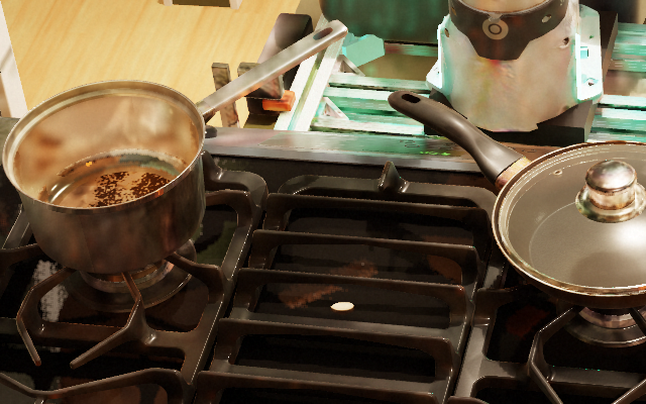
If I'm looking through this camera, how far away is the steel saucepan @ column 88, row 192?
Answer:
200cm
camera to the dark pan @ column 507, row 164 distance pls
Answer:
191cm
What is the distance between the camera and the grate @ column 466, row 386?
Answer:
181cm
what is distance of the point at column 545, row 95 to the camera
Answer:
223cm
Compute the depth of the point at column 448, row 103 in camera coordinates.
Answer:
228cm
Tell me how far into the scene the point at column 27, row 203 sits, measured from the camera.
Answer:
190cm
